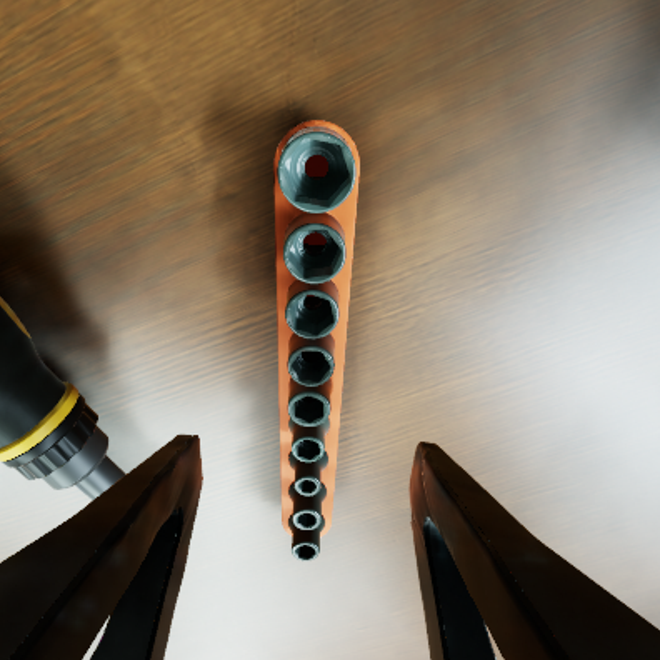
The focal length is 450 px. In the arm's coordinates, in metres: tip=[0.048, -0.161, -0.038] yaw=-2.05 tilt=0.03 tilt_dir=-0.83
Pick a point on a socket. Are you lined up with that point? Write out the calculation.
Socket: pixel (300, 257)
Where the gripper would land: (306, 424)
Gap right in the picture ~ -0.002 m
Gap up in the picture ~ 0.042 m
Picture right, in the arm's axes = (cos(yaw), sin(yaw)) = (cos(-2.05), sin(-2.05)) = (-0.461, -0.887)
Picture up, in the arm's axes = (-sin(yaw), cos(yaw)) = (0.887, -0.461)
Move = gap right * picture right + gap up * picture up = -0.002 * (-0.461, -0.887) + 0.042 * (0.887, -0.461) = (0.038, -0.018) m
New position = tip + move = (0.048, -0.161) + (0.038, -0.018) = (0.086, -0.179) m
Distance to move = sqrt(0.038**2 + (-0.018)**2) = 0.042 m
Lined up (within 0.02 m)? 0.042 >= 0.02, so no
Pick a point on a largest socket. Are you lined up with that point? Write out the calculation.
Largest socket: pixel (327, 185)
Where the gripper would land: (306, 424)
Gap right in the picture ~ 0.004 m
Gap up in the picture ~ 0.057 m
Picture right, in the arm's axes = (cos(yaw), sin(yaw)) = (cos(-2.05), sin(-2.05)) = (-0.461, -0.887)
Picture up, in the arm's axes = (-sin(yaw), cos(yaw)) = (0.887, -0.461)
Move = gap right * picture right + gap up * picture up = 0.004 * (-0.461, -0.887) + 0.057 * (0.887, -0.461) = (0.049, -0.030) m
New position = tip + move = (0.048, -0.161) + (0.049, -0.030) = (0.097, -0.191) m
Distance to move = sqrt(0.049**2 + (-0.030)**2) = 0.057 m
Lined up (within 0.02 m)? 0.057 >= 0.02, so no
